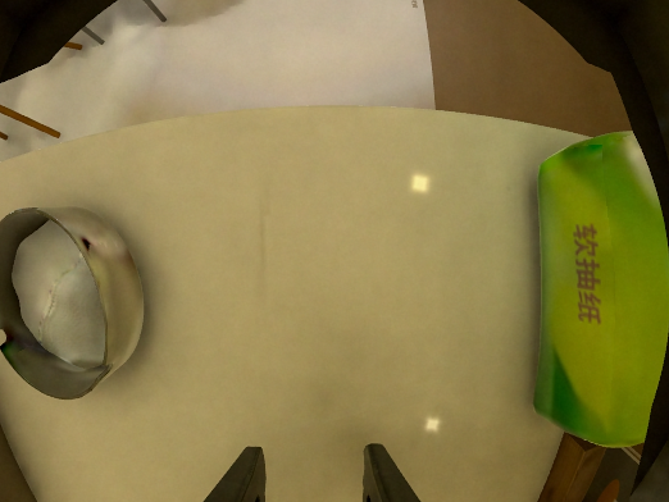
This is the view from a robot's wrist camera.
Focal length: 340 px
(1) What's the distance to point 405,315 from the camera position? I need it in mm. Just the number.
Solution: 132
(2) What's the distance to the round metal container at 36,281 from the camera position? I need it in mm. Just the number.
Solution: 113
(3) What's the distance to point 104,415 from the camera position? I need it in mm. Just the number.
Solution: 132
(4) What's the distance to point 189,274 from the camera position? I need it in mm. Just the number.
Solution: 125
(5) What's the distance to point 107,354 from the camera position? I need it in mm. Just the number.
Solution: 97
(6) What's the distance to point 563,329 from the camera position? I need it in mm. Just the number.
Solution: 112
